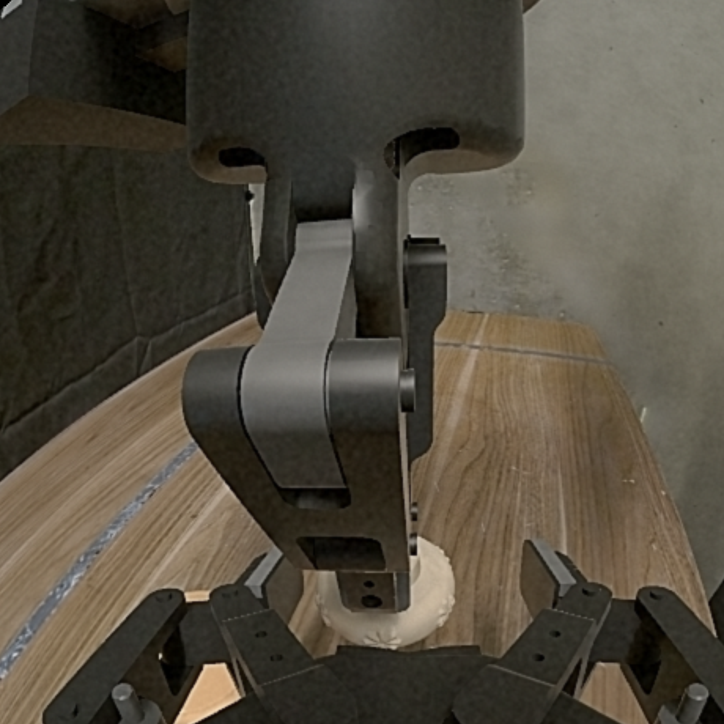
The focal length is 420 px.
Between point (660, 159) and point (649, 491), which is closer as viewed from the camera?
point (649, 491)

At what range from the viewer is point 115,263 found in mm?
580

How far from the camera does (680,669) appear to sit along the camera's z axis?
1.95 inches

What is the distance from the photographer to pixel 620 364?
777 millimetres

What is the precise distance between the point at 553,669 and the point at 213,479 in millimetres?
360

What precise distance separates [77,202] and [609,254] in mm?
904

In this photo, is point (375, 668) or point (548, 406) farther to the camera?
point (548, 406)

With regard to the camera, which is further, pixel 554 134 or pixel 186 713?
pixel 554 134

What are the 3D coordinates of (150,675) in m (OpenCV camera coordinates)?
(-0.051, 0.065, 0.067)

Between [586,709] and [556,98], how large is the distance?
900 millimetres

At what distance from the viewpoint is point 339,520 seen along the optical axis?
59mm

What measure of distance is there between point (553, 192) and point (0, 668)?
0.992 meters

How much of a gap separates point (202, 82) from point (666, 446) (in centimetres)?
105.2

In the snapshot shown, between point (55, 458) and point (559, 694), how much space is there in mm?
568

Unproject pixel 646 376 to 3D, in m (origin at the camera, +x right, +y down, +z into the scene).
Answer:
(0.602, 0.004, 0.762)

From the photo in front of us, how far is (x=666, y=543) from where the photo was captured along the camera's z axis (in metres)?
0.236

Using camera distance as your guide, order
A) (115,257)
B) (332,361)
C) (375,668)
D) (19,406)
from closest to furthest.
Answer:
(332,361) < (375,668) < (19,406) < (115,257)

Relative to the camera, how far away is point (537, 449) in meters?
0.371

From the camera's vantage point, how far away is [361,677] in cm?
6.3

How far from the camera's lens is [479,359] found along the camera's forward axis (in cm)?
59.4

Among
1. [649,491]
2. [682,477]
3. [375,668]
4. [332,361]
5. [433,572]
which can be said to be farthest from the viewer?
[682,477]

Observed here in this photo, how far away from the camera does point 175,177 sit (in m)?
0.675

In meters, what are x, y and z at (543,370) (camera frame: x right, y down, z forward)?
(0.251, 0.005, 0.551)
